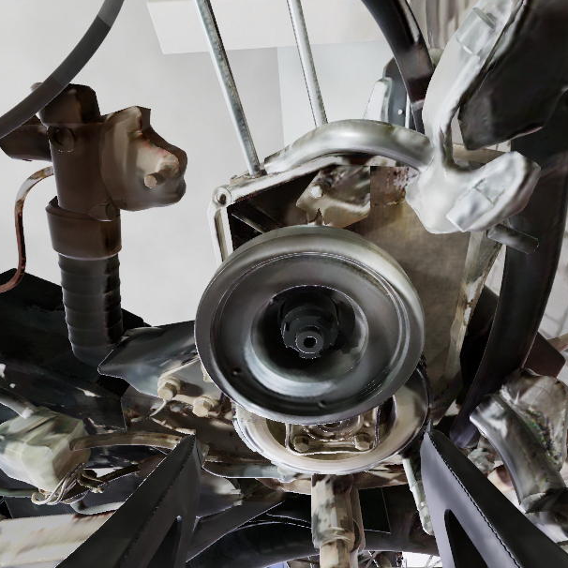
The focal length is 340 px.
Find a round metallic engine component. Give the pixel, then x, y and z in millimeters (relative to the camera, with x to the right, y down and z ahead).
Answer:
(385,306), at (46, 11, 148)

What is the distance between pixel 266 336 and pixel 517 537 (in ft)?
0.432

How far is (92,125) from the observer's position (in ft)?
0.706

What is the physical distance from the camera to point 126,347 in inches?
11.26

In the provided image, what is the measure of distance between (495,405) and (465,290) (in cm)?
7.9

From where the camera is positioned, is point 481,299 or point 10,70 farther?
point 10,70

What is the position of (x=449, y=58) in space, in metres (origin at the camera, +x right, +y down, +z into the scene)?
(0.057, -0.077, 0.119)

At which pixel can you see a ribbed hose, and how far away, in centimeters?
(87, 339), 27.5 centimeters

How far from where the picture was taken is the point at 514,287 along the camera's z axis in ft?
0.588

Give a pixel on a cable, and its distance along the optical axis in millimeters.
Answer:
[32,101], 196 millimeters

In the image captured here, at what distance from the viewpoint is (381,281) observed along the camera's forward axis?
0.140 metres

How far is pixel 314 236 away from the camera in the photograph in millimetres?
130

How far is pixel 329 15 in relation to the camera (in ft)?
4.152

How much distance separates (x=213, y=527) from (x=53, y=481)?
0.152 metres

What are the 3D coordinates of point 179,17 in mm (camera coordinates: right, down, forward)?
(-358, -921, 1294)

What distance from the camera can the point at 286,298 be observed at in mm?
167

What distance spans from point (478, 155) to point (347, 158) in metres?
0.081

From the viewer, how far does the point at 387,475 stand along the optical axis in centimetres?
29.0

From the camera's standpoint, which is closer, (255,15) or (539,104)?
(539,104)

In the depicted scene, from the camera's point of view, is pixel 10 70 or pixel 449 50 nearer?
pixel 449 50
